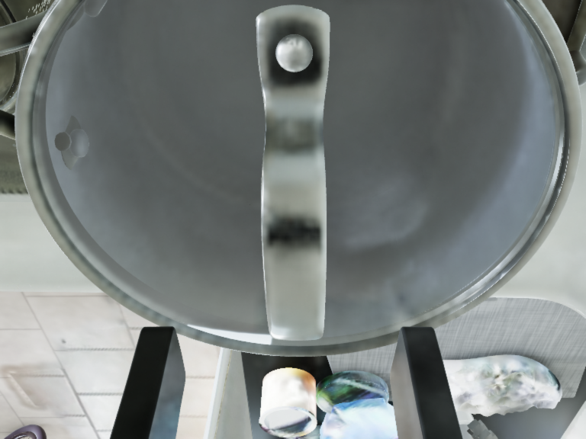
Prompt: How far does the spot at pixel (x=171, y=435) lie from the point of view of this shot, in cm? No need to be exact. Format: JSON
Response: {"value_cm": 12}

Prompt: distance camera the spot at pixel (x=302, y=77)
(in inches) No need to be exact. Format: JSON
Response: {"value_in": 5}

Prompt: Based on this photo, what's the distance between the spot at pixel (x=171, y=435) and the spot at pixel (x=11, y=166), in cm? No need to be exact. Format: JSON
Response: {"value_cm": 30}

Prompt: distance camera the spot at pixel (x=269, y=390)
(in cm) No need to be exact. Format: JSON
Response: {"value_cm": 75}

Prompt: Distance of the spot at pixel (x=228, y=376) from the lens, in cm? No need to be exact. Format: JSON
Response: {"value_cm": 159}

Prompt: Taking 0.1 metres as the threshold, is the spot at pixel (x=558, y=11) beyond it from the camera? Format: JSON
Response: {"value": true}

